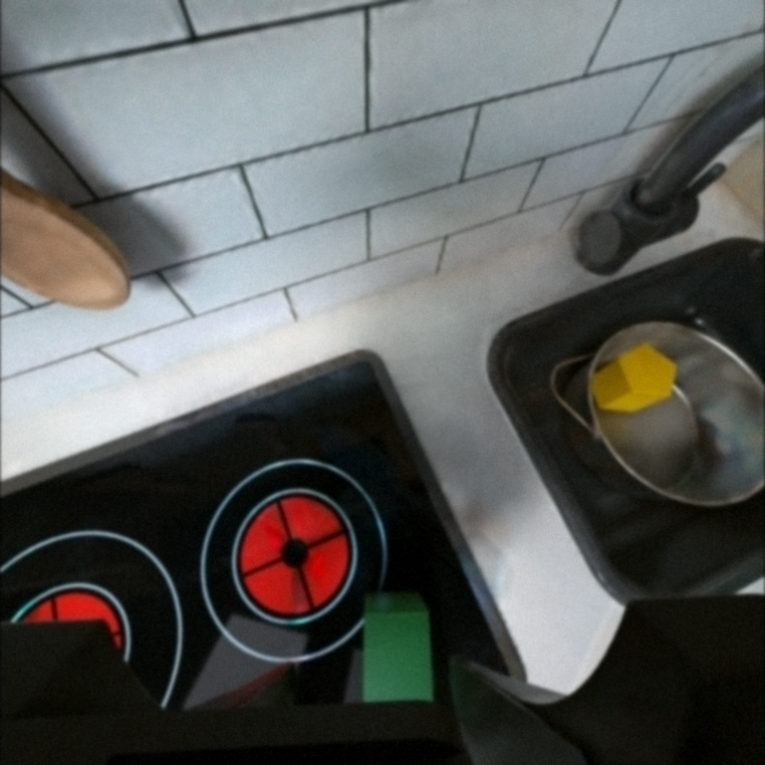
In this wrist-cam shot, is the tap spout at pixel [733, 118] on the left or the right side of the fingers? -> Right
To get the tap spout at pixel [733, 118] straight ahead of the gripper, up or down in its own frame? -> Up
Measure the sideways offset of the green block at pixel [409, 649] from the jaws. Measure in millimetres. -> Right: 14 mm
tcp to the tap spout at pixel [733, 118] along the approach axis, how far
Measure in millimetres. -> 78 mm
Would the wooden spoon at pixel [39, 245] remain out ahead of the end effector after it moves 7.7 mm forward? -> Yes
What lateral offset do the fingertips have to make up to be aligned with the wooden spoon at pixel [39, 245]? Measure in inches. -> Left: 3.9 in
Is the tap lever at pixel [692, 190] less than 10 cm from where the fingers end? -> No
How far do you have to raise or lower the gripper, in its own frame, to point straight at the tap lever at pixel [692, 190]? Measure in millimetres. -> Up: 191 mm
